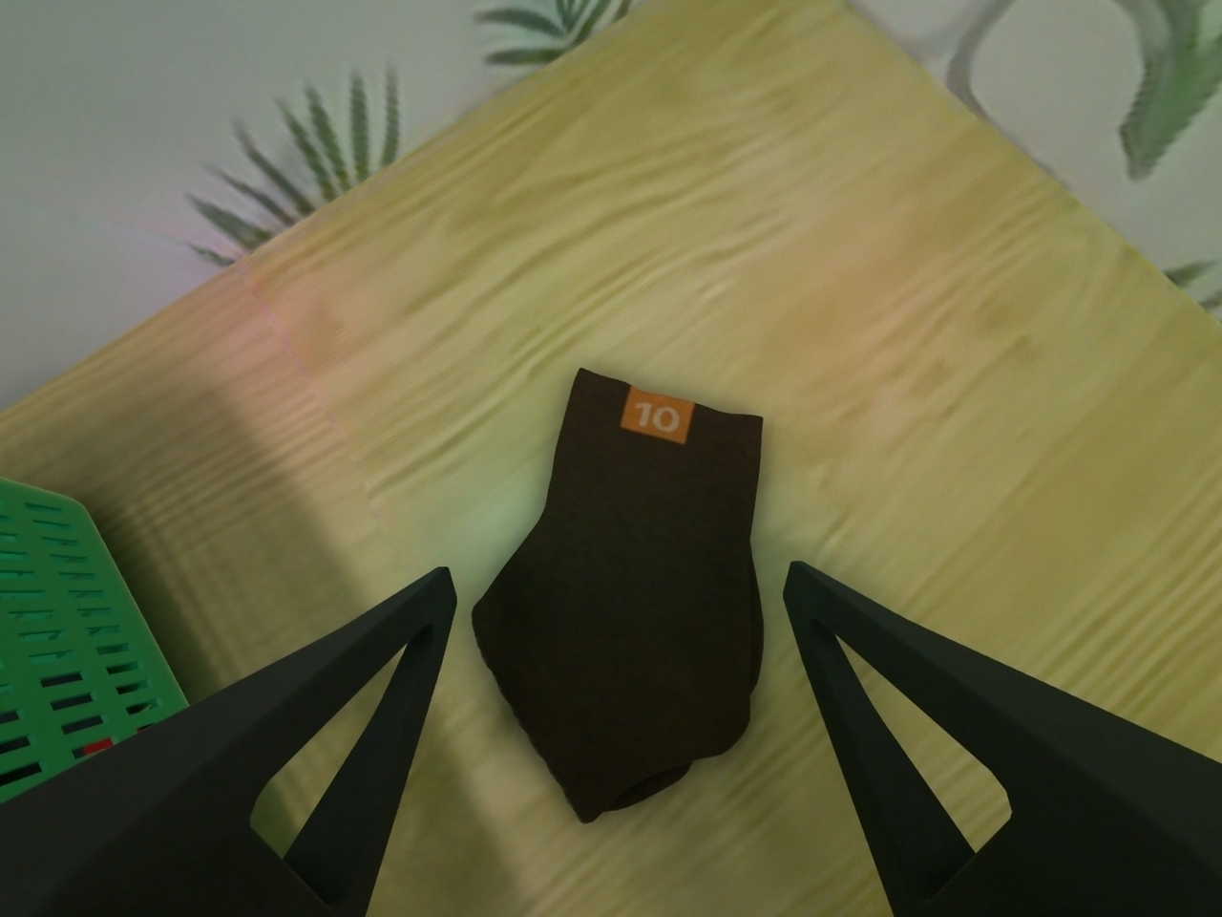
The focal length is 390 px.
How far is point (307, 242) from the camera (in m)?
0.18
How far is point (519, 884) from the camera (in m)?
0.14
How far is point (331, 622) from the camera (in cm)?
15.2
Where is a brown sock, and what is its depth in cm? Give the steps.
Location: (631, 671)
Edge pixels: (571, 809), (683, 399)
Size in the image = √((683 − 571)² + (809 − 399)²) = 425 px
True size ≈ 15.0 cm
Distance from the camera = focal length × true size ÷ size in the image = 390 × 15.0 ÷ 425 = 13.8 cm
